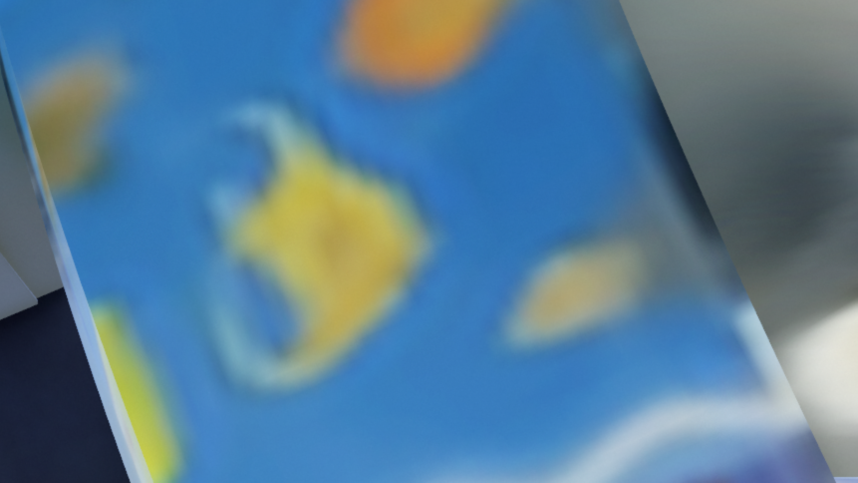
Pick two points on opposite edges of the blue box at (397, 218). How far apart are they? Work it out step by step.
Physical size ≈ 8.8 cm
Edges: (85, 352), (663, 104)
Size in pixels = √((663 − 85)² + (352 − 104)²) = 629 px
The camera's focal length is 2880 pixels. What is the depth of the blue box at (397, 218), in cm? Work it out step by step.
Distance from the camera = focal length × physical size / size in pixels = 2880 × 8.8 / 629 = 40.3 cm
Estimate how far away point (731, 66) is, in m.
0.456
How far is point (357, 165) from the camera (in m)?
0.407
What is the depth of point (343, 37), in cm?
42.1
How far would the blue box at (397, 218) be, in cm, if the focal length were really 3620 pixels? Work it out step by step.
Distance from the camera = focal length × physical size / size in pixels = 3620 × 8.8 / 629 = 50.6 cm
